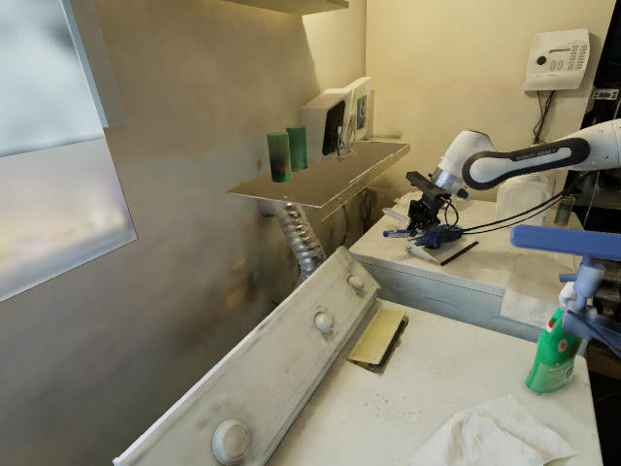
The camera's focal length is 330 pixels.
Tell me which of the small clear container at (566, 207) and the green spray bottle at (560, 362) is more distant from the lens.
small clear container
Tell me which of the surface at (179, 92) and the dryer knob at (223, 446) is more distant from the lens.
surface at (179, 92)
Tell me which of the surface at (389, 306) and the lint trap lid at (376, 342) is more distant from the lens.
surface at (389, 306)
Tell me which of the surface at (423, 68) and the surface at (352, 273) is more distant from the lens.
surface at (423, 68)
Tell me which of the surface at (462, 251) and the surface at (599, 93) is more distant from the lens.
surface at (599, 93)
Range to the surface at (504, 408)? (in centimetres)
68.0
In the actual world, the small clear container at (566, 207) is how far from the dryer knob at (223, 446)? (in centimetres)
131.2
